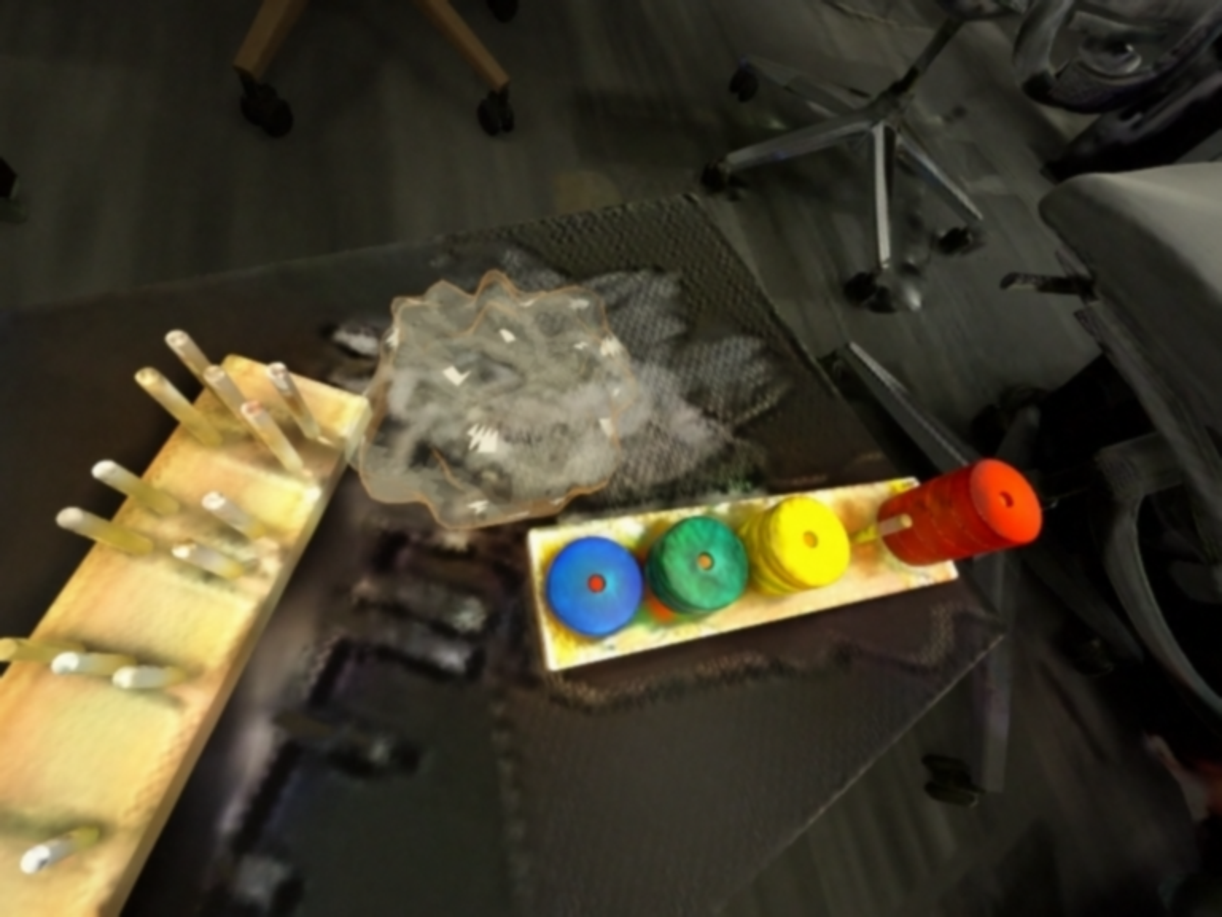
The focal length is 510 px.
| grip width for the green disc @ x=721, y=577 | 3.7 cm |
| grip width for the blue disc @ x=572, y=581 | 3.7 cm |
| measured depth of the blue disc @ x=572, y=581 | 18.6 cm |
